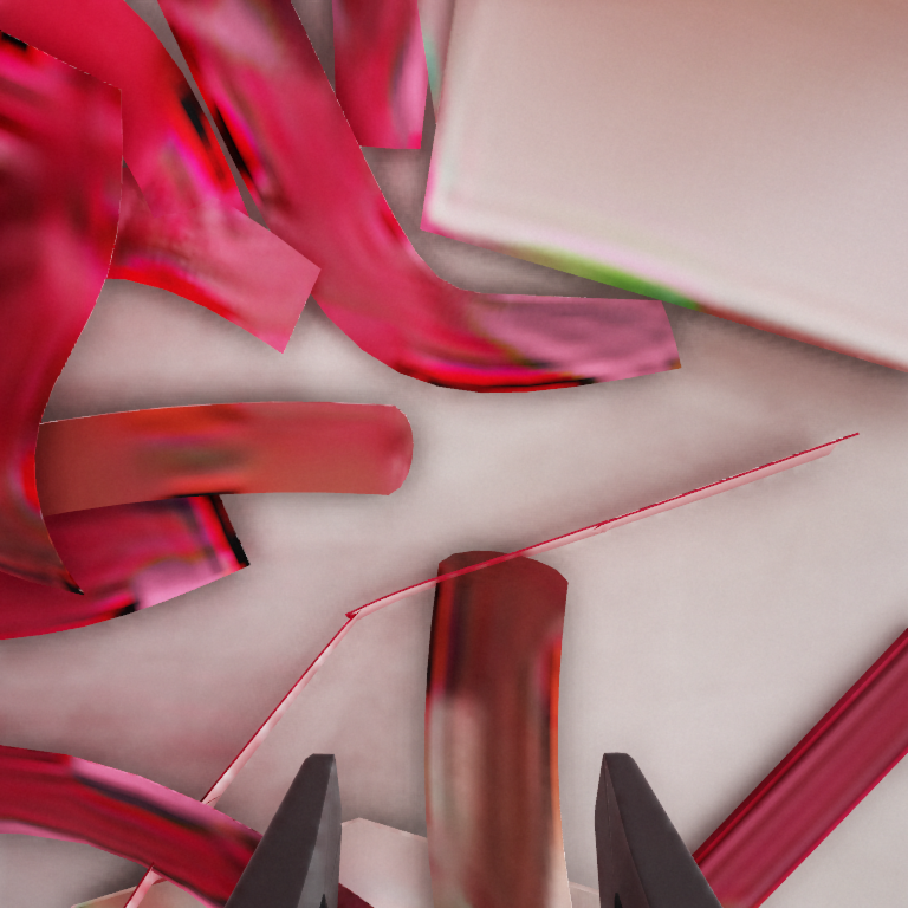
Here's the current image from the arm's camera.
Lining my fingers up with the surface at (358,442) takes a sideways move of 1.4 centimetres left.
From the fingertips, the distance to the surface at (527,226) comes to 7.3 centimetres.
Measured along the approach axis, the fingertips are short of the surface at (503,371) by 4.4 centimetres.
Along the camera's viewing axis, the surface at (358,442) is 12.8 centimetres out.
